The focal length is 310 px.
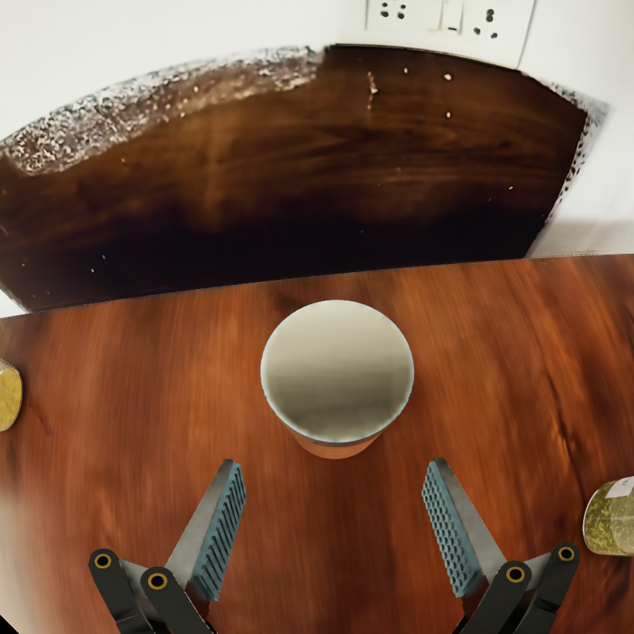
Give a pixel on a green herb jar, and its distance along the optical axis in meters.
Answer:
(606, 517), 0.142 meters

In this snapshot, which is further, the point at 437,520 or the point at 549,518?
the point at 549,518

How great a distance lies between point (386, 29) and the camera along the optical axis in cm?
21.2

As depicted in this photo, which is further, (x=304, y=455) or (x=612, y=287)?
(x=612, y=287)

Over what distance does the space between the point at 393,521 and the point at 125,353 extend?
29.2cm

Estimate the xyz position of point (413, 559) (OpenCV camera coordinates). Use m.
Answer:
(0.072, 0.189, 0.183)

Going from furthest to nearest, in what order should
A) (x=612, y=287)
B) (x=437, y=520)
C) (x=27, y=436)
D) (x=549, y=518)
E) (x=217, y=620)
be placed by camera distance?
(x=612, y=287) → (x=27, y=436) → (x=549, y=518) → (x=217, y=620) → (x=437, y=520)

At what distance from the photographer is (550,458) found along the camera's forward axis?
0.209 m

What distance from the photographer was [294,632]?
0.507ft

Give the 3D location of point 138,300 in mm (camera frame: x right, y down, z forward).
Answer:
(-202, -17, 314)

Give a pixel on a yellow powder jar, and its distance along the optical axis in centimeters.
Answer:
(1, 378), 22.0 centimeters

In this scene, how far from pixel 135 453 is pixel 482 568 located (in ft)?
0.898

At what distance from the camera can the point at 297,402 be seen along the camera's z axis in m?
0.141

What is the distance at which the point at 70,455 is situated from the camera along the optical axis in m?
0.224

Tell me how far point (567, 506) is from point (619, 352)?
201 millimetres

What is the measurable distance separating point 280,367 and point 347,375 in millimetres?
33

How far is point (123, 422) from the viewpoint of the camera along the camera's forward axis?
245 mm

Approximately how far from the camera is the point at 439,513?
0.332 ft

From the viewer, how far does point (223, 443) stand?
238mm
